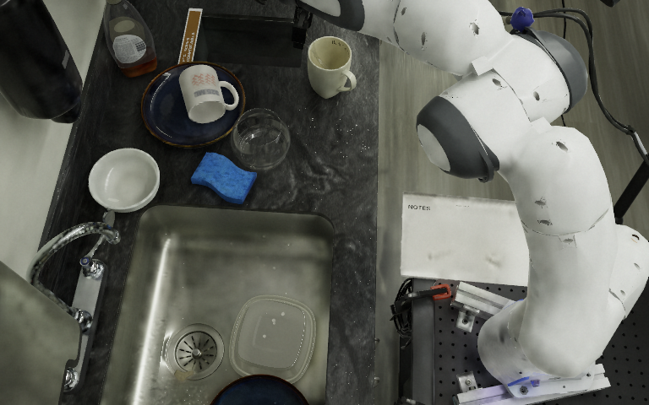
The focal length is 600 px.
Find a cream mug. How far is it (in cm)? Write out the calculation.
Position in the image: (328, 83)
Edge pixels: (325, 36), (335, 95)
Apparent size = sqrt((335 - 325)**2 + (95 - 36)**2) = 60 px
Actual size ~ 13.0 cm
Distance = focal length * actual size / apparent size = 600 * 13.0 / 60 = 130.0 cm
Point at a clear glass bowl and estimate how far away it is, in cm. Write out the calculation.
Position in the image: (256, 131)
Edge pixels: (238, 117), (282, 161)
Apparent size = sqrt((282 - 238)**2 + (161 - 117)**2) = 62 px
Actual size ~ 12.4 cm
Distance = focal length * actual size / apparent size = 600 * 12.4 / 62 = 120.0 cm
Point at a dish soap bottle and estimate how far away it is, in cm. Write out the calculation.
Position in the image: (133, 37)
Edge pixels: (106, 42), (150, 31)
Apparent size = sqrt((150 - 106)**2 + (42 - 31)**2) = 45 px
Actual size ~ 9.2 cm
Distance = focal length * actual size / apparent size = 600 * 9.2 / 45 = 122.7 cm
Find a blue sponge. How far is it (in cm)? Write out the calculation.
Position in the image: (233, 176)
Edge pixels: (198, 164), (249, 190)
Apparent size = sqrt((249 - 198)**2 + (190 - 164)**2) = 57 px
Actual size ~ 11.9 cm
Distance = focal length * actual size / apparent size = 600 * 11.9 / 57 = 125.3 cm
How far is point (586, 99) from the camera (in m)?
2.442
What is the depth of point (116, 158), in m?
1.222
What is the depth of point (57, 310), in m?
0.703
